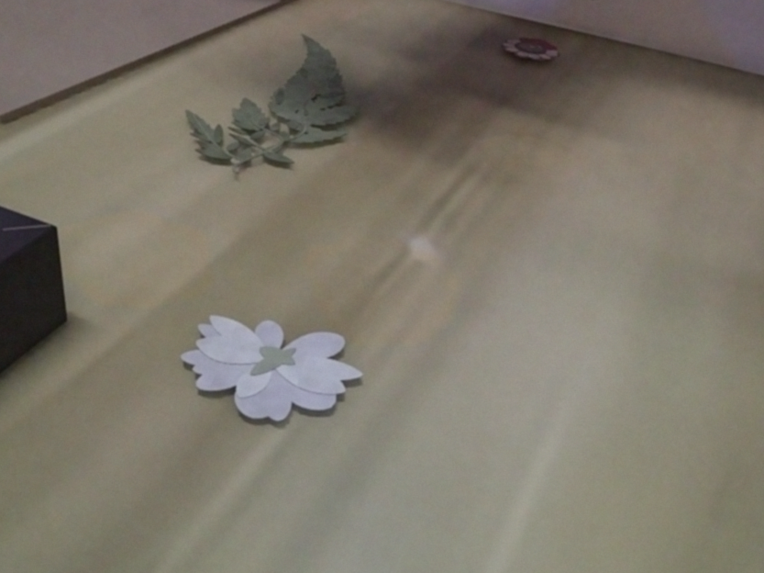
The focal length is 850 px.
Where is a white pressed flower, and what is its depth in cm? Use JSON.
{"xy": [229, 353], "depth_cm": 17.6}
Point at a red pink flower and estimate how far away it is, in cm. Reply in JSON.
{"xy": [531, 47], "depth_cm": 34.7}
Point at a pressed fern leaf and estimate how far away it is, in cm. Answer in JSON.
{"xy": [326, 80], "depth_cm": 29.8}
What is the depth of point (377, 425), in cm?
16.7
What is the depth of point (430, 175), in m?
0.25
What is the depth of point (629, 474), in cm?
16.4
